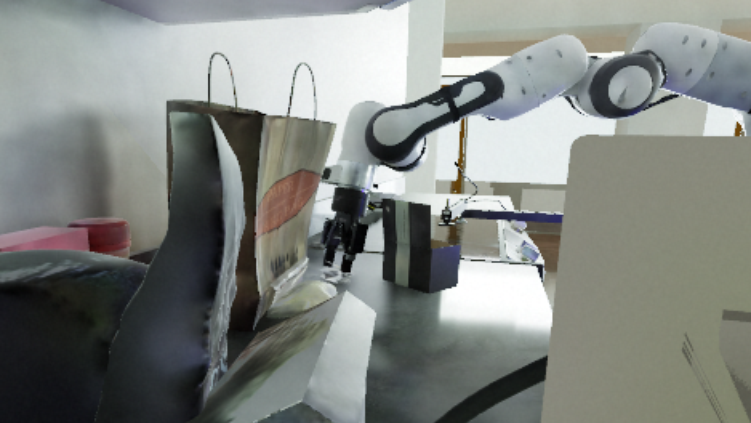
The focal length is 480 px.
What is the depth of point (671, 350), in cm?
6.7
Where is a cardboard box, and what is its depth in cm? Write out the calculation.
Position in the image: (410, 221)
Opposite edges: (420, 203), (422, 291)
Size in the image = √((422 − 420)² + (291 − 203)²) = 88 px
True size ≈ 16.7 cm
Depth = focal length × true size / size in the image = 480 × 16.7 / 88 = 91.1 cm
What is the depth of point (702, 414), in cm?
6.8
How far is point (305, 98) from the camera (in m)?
1.403
